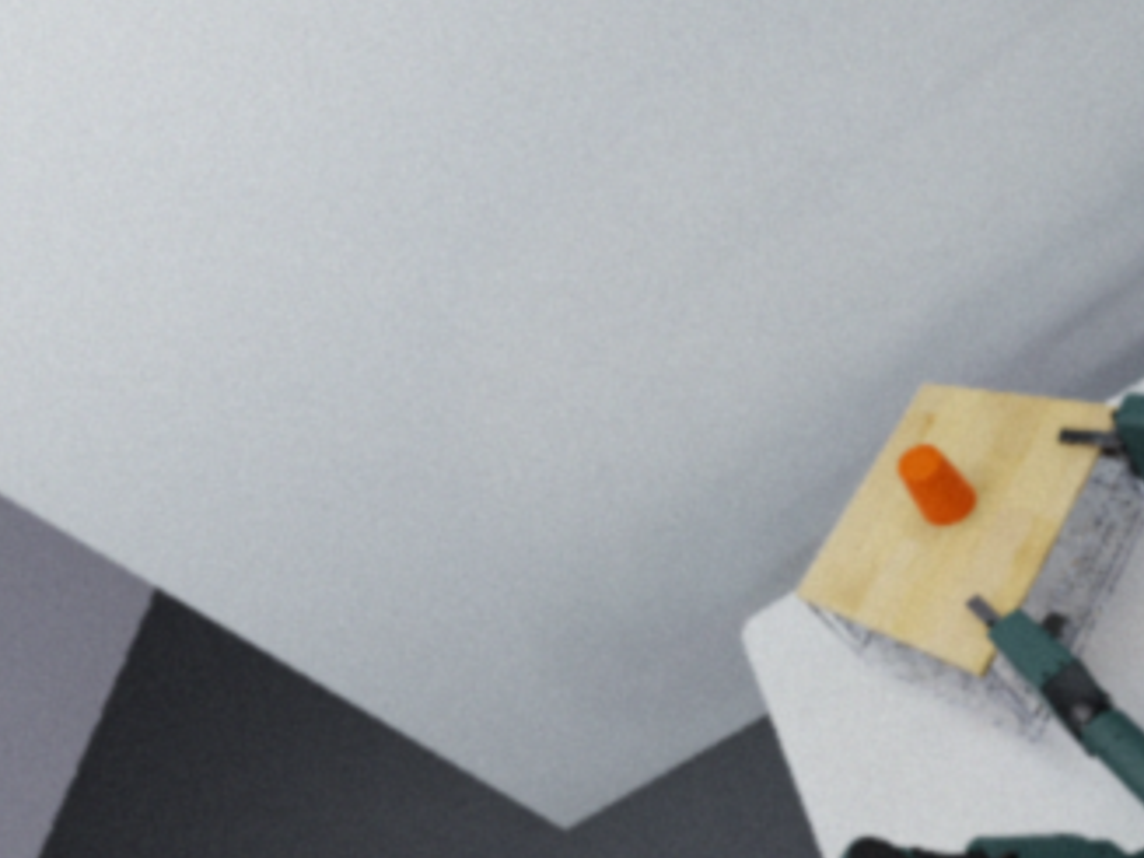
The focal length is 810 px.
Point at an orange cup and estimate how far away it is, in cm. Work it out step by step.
Pixel: (921, 471)
Edge pixels: (902, 457), (963, 518)
Size in pixels = sqrt((963 - 902)**2 + (518 - 457)**2) = 86 px
Physical size ~ 10.0 cm
Distance = focal length * physical size / size in pixels = 810 * 10.0 / 86 = 94.2 cm
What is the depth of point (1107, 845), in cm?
63.9
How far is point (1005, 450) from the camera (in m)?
1.002
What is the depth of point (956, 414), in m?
1.087
